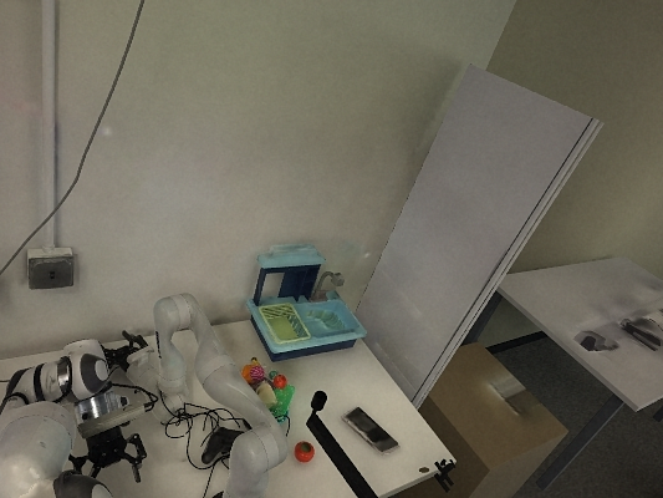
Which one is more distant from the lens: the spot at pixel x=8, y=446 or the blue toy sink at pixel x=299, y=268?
The blue toy sink at pixel x=299, y=268

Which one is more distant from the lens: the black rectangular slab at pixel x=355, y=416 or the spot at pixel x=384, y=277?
The spot at pixel x=384, y=277

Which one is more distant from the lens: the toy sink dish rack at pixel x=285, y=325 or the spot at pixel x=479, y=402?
The spot at pixel x=479, y=402

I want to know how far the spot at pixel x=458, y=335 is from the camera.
166 cm

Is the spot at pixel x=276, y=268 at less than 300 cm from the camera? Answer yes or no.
Yes

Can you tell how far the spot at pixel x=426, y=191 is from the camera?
178 cm

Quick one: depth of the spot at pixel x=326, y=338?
169 cm

